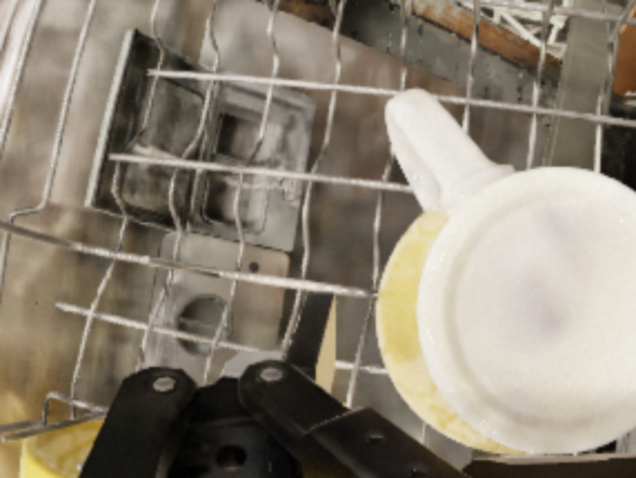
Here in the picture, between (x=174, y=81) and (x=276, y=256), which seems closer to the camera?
(x=174, y=81)

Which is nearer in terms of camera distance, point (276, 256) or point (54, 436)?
point (54, 436)

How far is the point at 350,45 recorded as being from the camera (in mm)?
450

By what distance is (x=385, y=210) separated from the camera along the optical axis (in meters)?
0.464

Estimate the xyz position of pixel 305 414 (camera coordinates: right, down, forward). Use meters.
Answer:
(-0.002, 0.028, 0.099)

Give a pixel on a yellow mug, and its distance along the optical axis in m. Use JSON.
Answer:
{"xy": [479, 290], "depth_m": 0.130}

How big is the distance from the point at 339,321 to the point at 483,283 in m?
0.316

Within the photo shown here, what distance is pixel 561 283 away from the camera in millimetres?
128

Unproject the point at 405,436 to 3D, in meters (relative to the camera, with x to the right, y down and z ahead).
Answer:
(0.012, 0.028, 0.087)

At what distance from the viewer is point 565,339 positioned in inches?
4.98

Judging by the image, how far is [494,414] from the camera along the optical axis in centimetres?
12.4

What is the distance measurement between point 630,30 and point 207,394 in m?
0.635

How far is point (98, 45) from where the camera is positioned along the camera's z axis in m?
0.317

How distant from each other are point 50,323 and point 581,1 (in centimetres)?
33.6

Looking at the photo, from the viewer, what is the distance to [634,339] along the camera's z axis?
0.124 m

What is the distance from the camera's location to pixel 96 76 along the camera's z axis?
0.317 m
